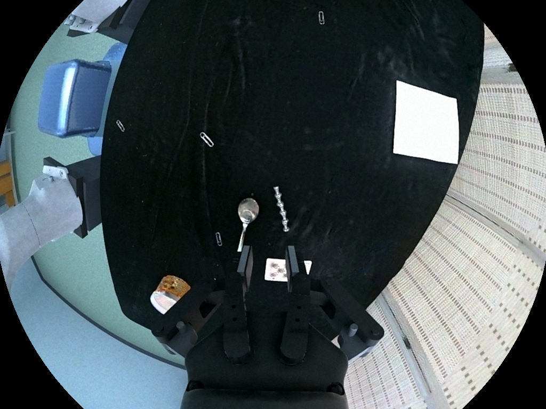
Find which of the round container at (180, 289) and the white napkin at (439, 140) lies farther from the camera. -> round container
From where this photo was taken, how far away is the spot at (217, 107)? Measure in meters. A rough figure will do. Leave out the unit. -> 0.25
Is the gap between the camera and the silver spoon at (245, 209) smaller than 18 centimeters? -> no
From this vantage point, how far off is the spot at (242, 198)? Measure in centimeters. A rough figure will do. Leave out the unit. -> 31
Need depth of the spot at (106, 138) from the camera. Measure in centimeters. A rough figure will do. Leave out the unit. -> 26
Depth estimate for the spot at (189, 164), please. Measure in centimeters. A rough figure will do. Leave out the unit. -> 28
